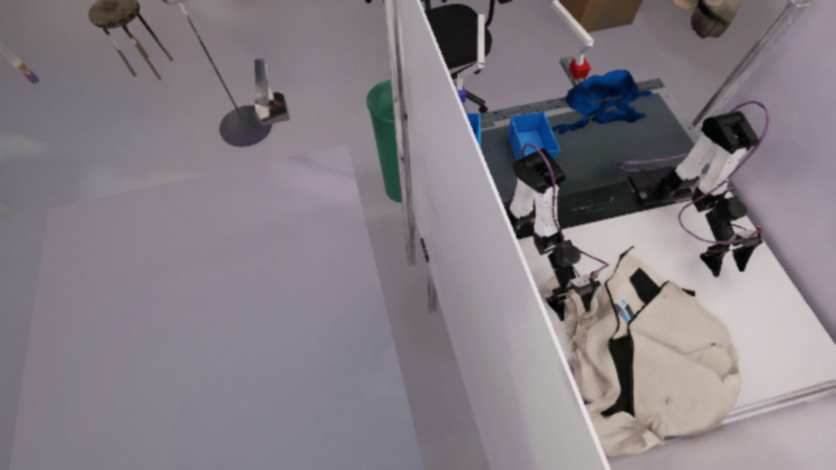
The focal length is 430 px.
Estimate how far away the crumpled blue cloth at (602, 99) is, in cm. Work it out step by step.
Actual size ≈ 38.4 cm
Edges: (568, 105), (651, 91)
Size in the image = sqrt((651 - 568)^2 + (105 - 91)^2) = 84 px
Depth = focal length * actual size / size in the image = 430 * 38.4 / 84 = 196.6 cm
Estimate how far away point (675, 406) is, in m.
1.250
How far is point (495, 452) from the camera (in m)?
1.107
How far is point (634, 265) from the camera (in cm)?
152.5
